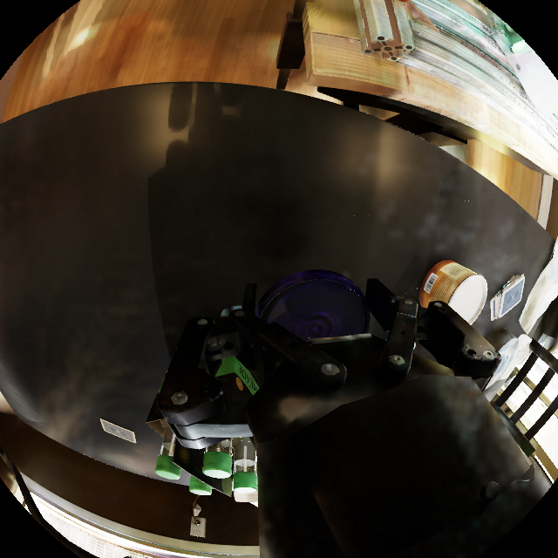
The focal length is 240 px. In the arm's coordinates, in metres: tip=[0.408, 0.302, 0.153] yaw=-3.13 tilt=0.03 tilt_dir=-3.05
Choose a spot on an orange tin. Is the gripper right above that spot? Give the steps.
Orange tin: pixel (451, 278)
Where the gripper would land: (293, 253)
Error right in the picture ~ 0.195 m
Error up in the picture ~ -0.023 m
Picture right, in the arm's axes = (cos(yaw), sin(yaw)) = (cos(-3.13), sin(-3.13)) = (-1.000, -0.012)
Picture up, in the arm's axes = (-sin(yaw), cos(yaw)) = (0.012, -1.000)
Move = error right * picture right + error up * picture up = 0.195 * (-1.000, -0.012) + (-0.023) * (0.012, -1.000) = (-0.195, 0.021) m
Goal = tip + move = (0.408, 0.302) + (-0.195, 0.021) = (0.213, 0.323) m
Length of the move = sqrt((-0.195)**2 + 0.021**2) = 0.196 m
Lined up (within 0.02 m)? 0.196 >= 0.02, so no
